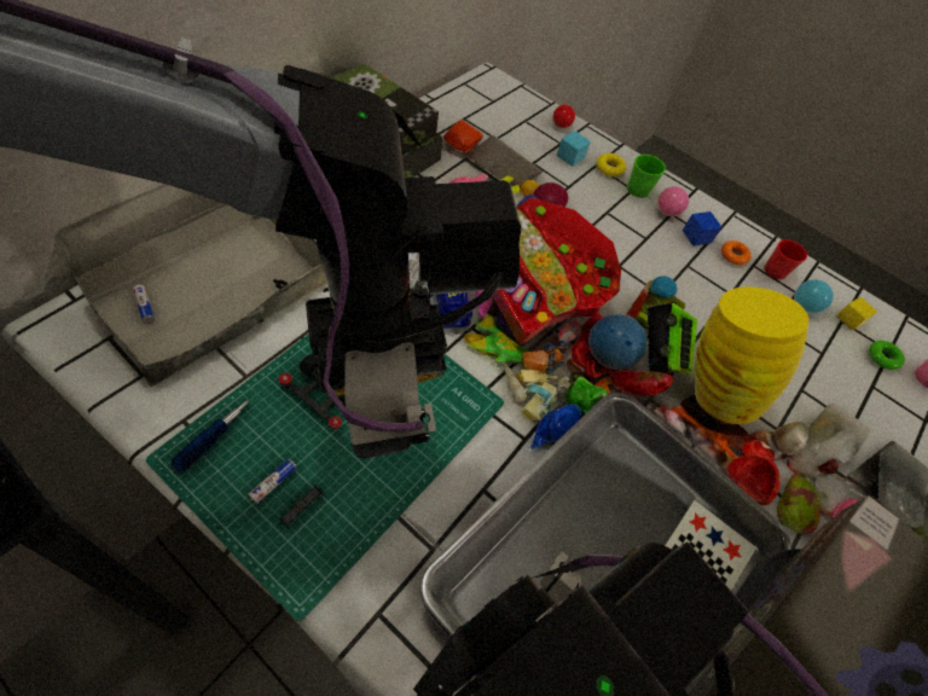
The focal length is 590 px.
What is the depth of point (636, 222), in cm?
86.1
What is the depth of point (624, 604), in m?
0.243
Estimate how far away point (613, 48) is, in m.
1.528
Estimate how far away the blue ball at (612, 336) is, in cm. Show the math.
True size ≈ 6.3 cm
Edges: (597, 321), (637, 361)
Apparent size = √((637 - 597)² + (361 - 321)²) = 57 px
Distance from the camera = focal length × true size / apparent size = 590 × 6.3 / 57 = 65.2 cm
